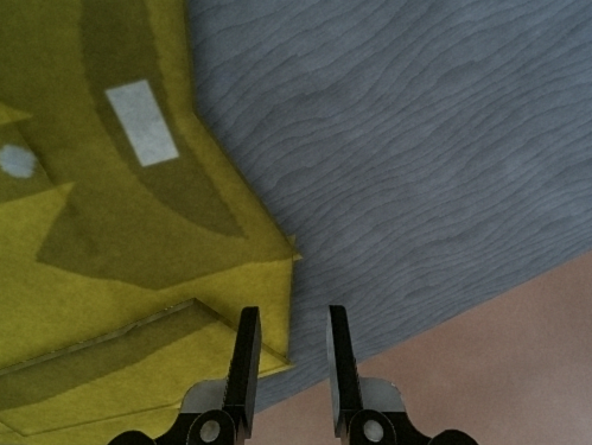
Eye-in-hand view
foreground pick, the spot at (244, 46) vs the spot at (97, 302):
The spot at (244, 46).
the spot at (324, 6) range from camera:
9.0 cm.
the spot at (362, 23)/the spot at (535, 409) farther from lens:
The spot at (535, 409).
